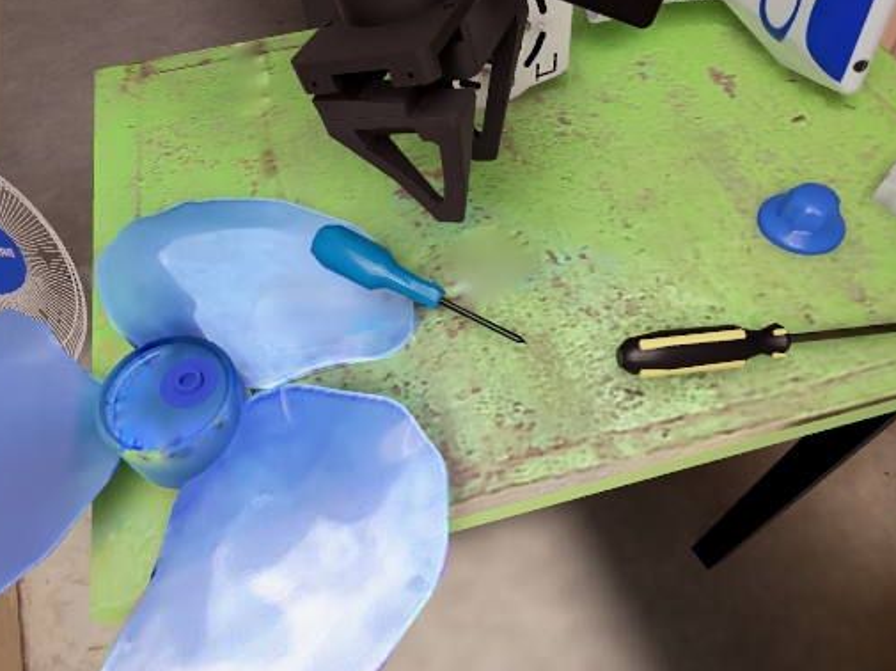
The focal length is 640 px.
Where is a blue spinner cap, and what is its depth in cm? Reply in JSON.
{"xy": [820, 221], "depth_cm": 41.4}
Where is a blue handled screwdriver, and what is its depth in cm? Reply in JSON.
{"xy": [362, 260], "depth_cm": 40.0}
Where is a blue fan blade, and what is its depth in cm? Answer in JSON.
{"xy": [268, 577], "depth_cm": 31.3}
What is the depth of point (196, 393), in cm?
34.1
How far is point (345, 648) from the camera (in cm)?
29.0
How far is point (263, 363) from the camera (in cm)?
39.4
